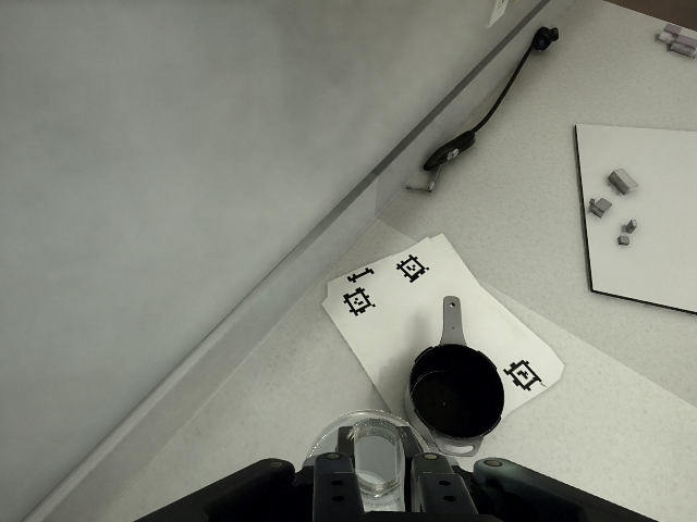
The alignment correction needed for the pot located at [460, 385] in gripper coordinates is 6 in to the right and 2 in down.
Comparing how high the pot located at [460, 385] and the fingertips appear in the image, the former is higher.
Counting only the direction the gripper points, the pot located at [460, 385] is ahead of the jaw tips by 16 in.
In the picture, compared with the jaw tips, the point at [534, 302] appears higher.
